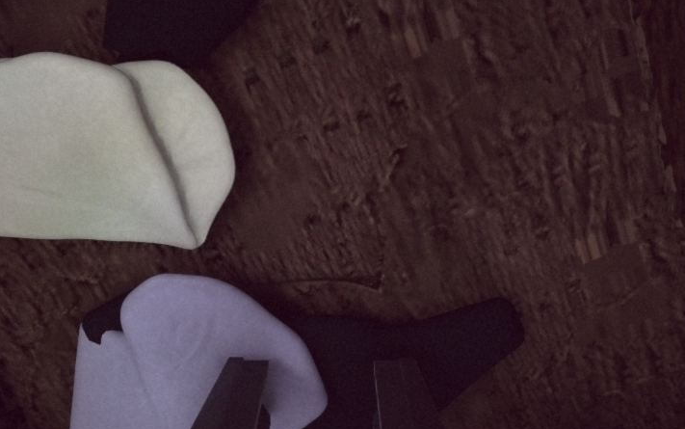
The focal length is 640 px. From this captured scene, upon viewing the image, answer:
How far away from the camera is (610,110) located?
19.5 cm

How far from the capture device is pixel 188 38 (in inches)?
6.70

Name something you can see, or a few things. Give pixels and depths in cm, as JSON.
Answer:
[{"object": "cream sock", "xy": [118, 158], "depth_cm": 17.4}]

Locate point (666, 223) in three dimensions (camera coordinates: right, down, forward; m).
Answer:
(0.105, 0.003, 0.207)

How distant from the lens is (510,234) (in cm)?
20.8

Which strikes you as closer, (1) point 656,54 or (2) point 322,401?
(1) point 656,54

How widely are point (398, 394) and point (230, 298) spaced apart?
56 millimetres

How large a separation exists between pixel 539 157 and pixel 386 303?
0.069 m

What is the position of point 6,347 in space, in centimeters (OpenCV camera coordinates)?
(-11.6, 4.6, 22.0)

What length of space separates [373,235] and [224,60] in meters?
0.072

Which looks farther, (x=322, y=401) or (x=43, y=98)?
(x=322, y=401)

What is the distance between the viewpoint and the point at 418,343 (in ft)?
0.675

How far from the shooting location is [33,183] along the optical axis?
18.5 cm

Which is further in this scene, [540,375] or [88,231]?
[540,375]

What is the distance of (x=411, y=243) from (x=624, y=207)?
6.9 cm

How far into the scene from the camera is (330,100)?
196 mm

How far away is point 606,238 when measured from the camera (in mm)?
209

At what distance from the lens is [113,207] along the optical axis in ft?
0.613
